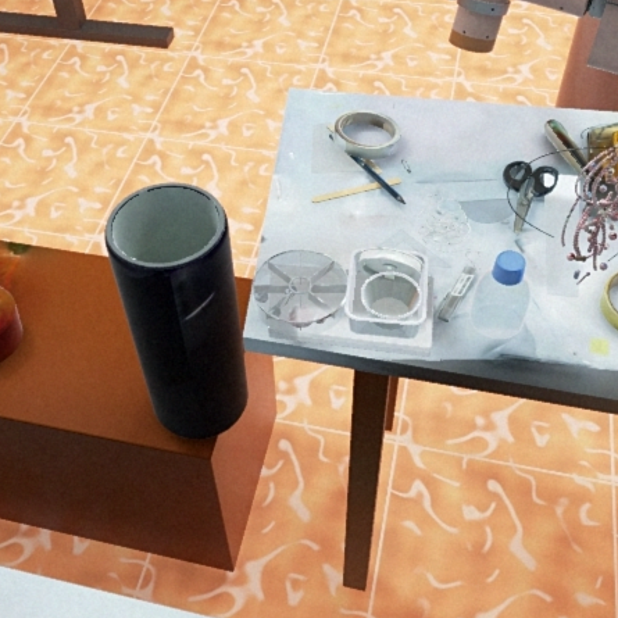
Operator: Quick one: depth of the hanging bead necklaces located at x=602, y=203 in inches? Leave out the unit.
Robot: 26.6
Operator: Quick one: depth of the clear bottle located at x=493, y=313 in inches? Leave out the unit.
Robot: 32.0
Operator: Quick one: depth of the clear plastic container located at x=338, y=333 in inches? Leave out the unit.
Robot: 32.8
Operator: Quick one: depth of the tall dark container located at x=182, y=234 in inches? Leave out the unit.
Robot: 39.8
Operator: Quick one: depth of point x=375, y=477 in inches? Leave out the unit.
Robot: 43.7
